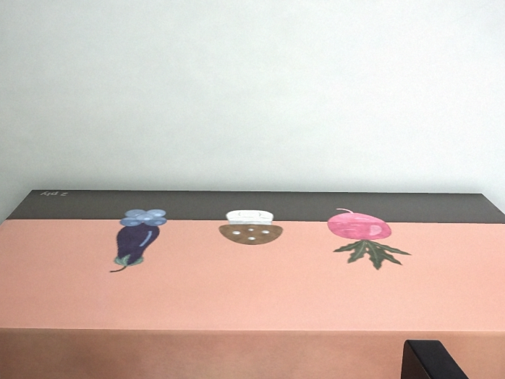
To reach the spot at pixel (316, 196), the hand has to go right.
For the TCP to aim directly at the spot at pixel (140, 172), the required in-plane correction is 4 cm left and 1 cm up.
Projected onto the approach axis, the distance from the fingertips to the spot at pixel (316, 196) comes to 16 cm.
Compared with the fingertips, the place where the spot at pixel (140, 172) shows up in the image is higher.
